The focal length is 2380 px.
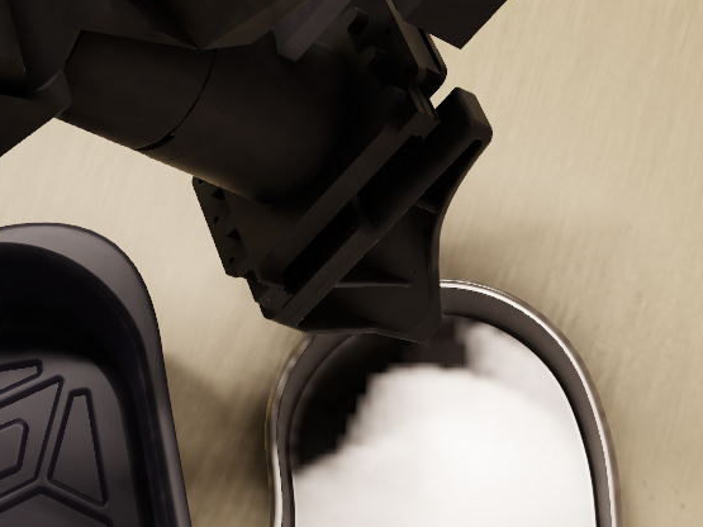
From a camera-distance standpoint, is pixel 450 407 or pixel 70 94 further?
pixel 450 407

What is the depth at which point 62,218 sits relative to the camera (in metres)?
0.907

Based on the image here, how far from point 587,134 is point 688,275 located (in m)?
0.068

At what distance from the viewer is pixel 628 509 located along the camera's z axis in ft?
2.837

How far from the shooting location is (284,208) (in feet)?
2.556

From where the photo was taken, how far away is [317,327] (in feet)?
2.656

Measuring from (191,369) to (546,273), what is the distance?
0.138 m

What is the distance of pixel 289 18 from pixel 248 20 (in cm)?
6.3

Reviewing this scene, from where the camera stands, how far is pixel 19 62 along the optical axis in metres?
0.672

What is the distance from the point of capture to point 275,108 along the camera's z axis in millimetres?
752

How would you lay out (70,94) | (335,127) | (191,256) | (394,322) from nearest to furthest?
(70,94) → (335,127) → (394,322) → (191,256)

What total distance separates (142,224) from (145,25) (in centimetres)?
23.0

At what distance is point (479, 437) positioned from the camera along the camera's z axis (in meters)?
0.874

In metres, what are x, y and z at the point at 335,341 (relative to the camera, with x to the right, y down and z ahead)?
(-0.006, 0.029, 0.885)

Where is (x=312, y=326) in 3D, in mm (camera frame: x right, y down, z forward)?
(-13, 21, 808)

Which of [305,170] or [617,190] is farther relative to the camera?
[617,190]

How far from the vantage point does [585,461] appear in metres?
0.871

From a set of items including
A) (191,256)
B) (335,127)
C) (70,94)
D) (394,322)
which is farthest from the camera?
(191,256)

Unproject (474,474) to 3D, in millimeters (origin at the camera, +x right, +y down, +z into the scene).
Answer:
(45, 77, 869)

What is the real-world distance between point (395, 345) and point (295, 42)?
0.560 ft

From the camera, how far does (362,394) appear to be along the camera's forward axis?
881mm

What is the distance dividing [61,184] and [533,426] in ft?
0.665

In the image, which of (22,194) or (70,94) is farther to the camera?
(22,194)
